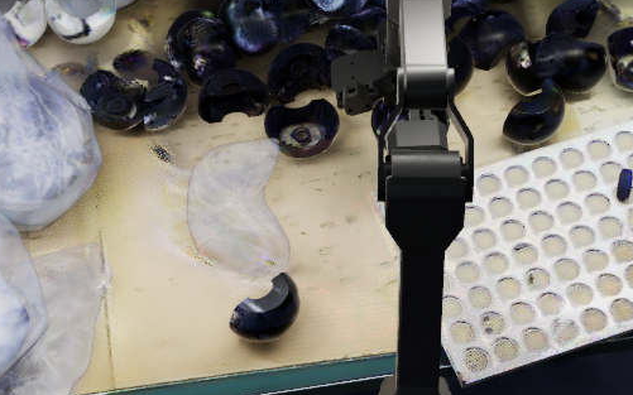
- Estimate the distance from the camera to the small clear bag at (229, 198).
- 5.7 feet
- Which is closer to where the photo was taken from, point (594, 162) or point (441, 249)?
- Point (441, 249)
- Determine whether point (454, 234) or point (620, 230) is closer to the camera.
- Point (454, 234)
